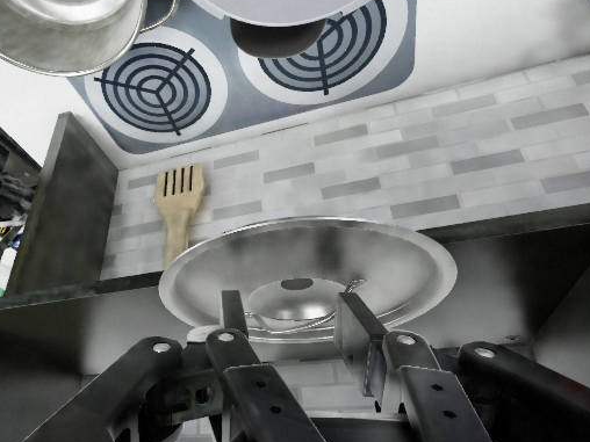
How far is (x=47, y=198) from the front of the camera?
0.973 feet

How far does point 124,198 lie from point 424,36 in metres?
0.28

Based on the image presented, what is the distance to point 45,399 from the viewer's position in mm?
258

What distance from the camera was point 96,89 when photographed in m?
0.34

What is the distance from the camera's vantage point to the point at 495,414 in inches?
5.30

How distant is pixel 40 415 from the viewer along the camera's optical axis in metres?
0.25

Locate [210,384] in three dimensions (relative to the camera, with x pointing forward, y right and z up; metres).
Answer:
(0.115, -0.024, -0.045)

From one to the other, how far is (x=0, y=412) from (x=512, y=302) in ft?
0.92

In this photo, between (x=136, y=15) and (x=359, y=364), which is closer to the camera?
(x=359, y=364)

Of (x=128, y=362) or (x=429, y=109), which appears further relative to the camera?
(x=429, y=109)

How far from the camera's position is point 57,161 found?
1.042ft

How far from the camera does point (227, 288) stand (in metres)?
0.18

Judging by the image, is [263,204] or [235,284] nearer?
[235,284]

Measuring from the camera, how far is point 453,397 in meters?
0.10

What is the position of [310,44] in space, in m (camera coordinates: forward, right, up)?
(0.248, 0.004, 0.095)

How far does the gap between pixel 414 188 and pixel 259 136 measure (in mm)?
142

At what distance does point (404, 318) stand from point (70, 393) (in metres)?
0.24

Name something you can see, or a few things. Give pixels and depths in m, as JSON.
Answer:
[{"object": "wooden spatula", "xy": [181, 198], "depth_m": 0.363}]
